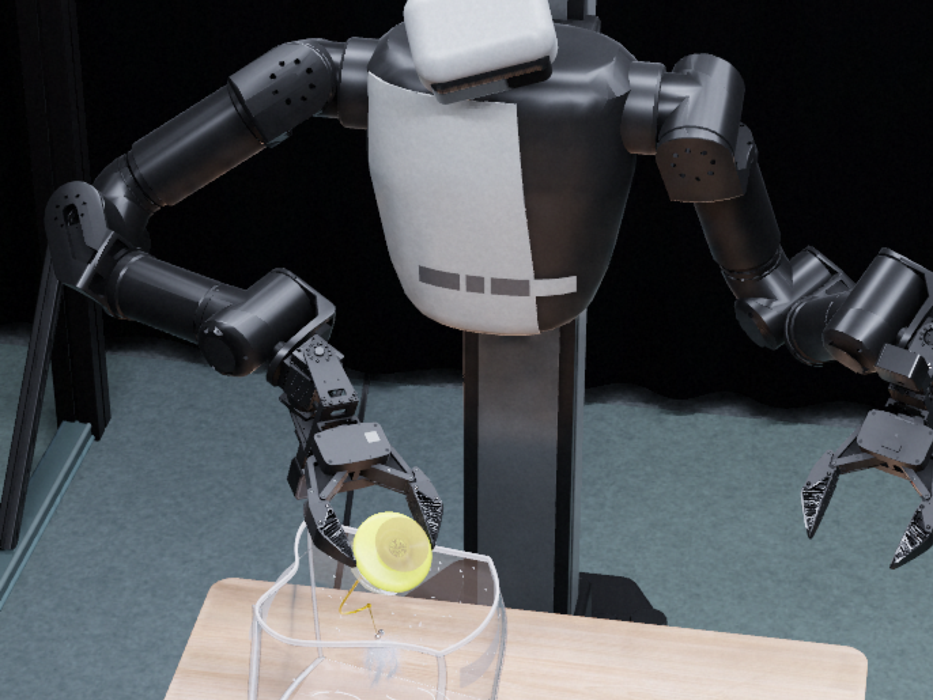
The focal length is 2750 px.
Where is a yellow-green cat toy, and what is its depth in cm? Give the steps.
Pixel: (399, 553)
Edges: (356, 561), (428, 573)
Span in pixels = √((428 - 356)² + (573 - 561)²) = 73 px
Real span ≈ 8.0 cm
Depth = focal length · real span / span in pixels = 2750 · 8.0 / 73 = 301.4 cm
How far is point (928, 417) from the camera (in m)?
2.962
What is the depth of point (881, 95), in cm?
450.0
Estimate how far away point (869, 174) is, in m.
4.582
